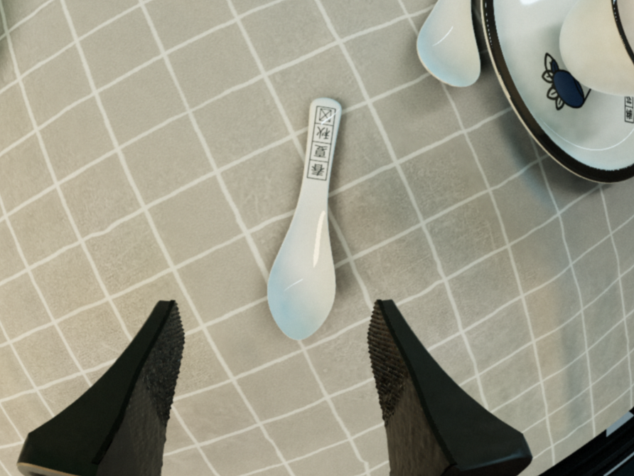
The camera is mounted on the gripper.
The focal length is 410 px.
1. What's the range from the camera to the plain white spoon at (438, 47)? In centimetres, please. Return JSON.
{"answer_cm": 21.6}
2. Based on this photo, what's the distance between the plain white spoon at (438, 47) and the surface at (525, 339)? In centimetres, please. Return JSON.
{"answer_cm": 20.1}
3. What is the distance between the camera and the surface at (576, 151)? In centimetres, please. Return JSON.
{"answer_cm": 22.9}
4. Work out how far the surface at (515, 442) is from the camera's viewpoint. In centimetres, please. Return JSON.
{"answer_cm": 7.8}
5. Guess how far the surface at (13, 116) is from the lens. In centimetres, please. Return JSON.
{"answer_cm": 20.1}
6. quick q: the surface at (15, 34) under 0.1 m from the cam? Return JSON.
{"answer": false}
